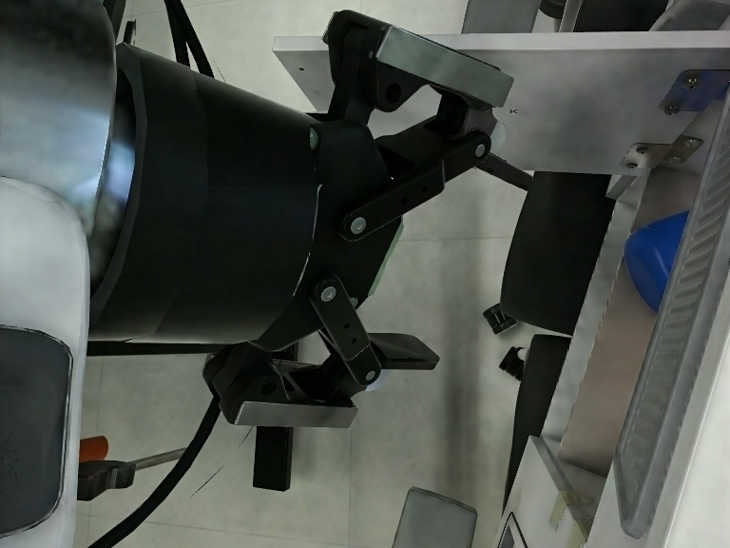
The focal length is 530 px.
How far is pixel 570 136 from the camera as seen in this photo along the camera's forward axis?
0.36 meters

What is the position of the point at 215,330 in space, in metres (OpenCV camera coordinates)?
(-0.039, 0.015, 0.137)

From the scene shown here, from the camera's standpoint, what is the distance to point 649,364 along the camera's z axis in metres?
0.21

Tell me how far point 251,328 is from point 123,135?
0.06 meters

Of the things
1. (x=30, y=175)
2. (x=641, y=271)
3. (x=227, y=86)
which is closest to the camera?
(x=30, y=175)

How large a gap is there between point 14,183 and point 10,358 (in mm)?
28

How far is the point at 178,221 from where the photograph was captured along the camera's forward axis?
11.2cm

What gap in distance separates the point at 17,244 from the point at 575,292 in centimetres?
54.4

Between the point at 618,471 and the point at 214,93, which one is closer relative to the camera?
the point at 214,93

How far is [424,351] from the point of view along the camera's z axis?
0.808 feet

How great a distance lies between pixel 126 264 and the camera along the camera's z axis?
4.27 inches

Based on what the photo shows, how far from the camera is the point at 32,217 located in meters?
0.09

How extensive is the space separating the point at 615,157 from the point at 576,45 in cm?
15.0

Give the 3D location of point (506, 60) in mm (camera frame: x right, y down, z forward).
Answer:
(74, -111, 274)

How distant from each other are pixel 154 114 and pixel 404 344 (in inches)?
6.36

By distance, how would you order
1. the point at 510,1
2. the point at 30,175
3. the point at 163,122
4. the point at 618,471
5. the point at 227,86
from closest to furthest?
the point at 30,175 < the point at 163,122 < the point at 227,86 < the point at 618,471 < the point at 510,1

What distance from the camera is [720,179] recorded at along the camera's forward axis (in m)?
0.19

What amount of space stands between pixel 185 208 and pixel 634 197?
46.9 cm

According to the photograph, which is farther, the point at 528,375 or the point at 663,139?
the point at 528,375

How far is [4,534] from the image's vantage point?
7.9 centimetres

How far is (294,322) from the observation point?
0.18 metres

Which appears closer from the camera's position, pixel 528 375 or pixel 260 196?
pixel 260 196

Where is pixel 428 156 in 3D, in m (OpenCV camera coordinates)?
(0.022, -0.040, 0.180)
